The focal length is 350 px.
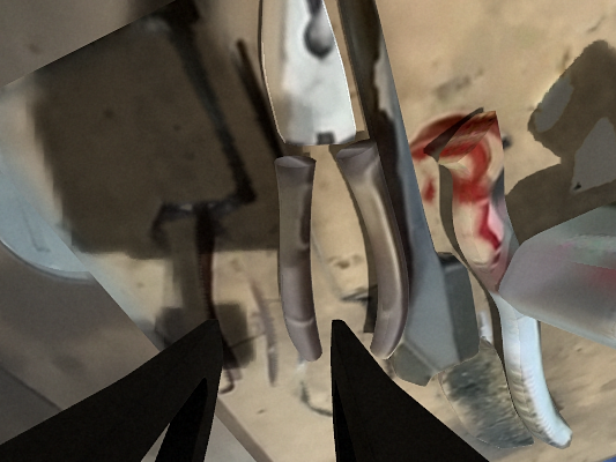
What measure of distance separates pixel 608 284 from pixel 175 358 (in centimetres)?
15.5

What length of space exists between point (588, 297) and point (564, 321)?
0.72 inches

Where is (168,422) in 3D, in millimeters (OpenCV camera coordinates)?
(-25, 34, 63)

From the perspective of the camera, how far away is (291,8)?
0.405 feet

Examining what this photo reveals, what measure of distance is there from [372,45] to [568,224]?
121 millimetres

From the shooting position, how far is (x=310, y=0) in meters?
0.12

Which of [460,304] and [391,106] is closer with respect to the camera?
[391,106]

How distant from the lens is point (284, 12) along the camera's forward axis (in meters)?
0.12

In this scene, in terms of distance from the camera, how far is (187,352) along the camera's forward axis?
2.81 inches

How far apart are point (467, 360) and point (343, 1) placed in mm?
210

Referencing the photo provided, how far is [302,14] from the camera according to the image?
0.12 m

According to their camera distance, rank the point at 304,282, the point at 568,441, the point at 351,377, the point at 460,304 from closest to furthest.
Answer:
the point at 351,377
the point at 304,282
the point at 460,304
the point at 568,441

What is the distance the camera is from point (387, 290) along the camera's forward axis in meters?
0.17

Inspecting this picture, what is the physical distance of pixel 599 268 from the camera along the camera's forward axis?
137 mm

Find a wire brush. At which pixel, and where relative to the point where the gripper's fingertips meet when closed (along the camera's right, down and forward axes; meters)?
(479,233), offset (0.089, -0.028, 0.068)

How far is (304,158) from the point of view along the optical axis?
154mm

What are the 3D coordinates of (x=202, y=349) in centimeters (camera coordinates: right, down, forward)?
(-2.4, 2.7, 8.0)

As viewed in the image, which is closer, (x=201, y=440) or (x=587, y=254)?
(x=201, y=440)

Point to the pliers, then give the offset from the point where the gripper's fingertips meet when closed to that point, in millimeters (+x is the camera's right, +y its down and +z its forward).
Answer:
(287, 61), offset (1, -92, 33)
